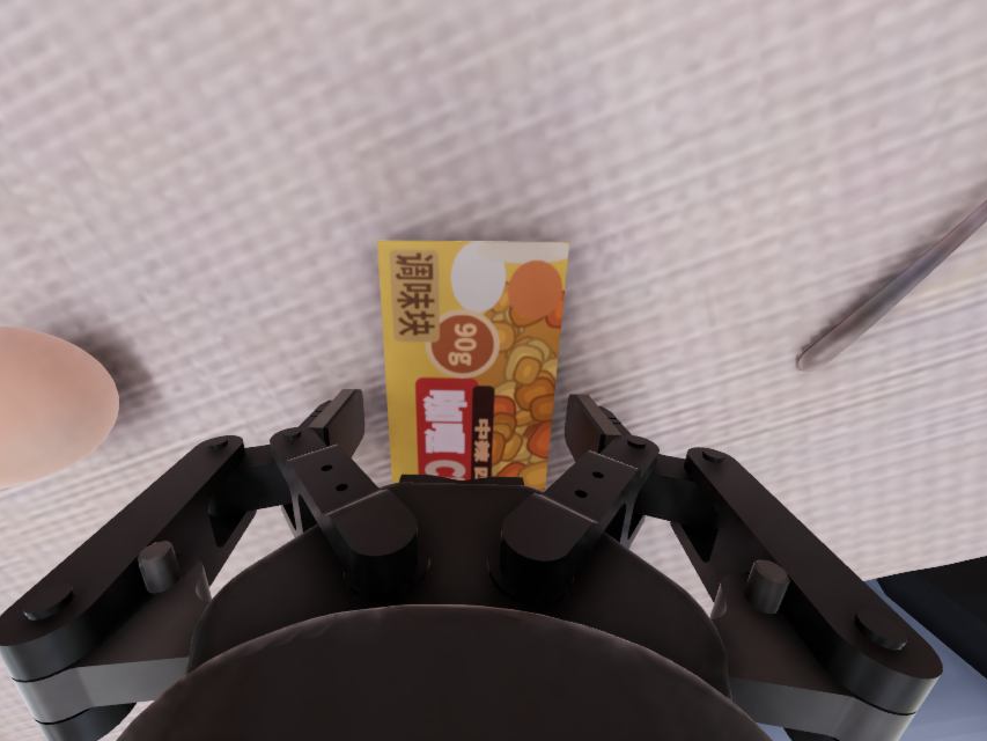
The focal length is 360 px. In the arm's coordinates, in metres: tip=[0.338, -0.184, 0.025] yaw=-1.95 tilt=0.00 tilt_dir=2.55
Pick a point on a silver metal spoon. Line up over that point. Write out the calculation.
Silver metal spoon: pixel (824, 352)
Spot straight below the gripper: (465, 395)
Offset right in the image ~ 0.155 m
Offset up in the image ~ 0.025 m
Image right, in the arm's axes = (cos(yaw), sin(yaw)) = (cos(-1.95), sin(-1.95)) = (-0.370, -0.929)
Image up, in the arm's axes = (-sin(yaw), cos(yaw)) = (0.929, -0.370)
Move = offset right * image right + offset up * image up = 0.155 * (-0.370, -0.929) + 0.025 * (0.929, -0.370) = (-0.034, -0.153) m
New position = tip + move = (0.338, -0.184) + (-0.034, -0.153) = (0.304, -0.337) m
Length of the move = sqrt((-0.034)**2 + (-0.153)**2) = 0.157 m
Already lined up (within 0.02 m)? 0.157 >= 0.02, so no
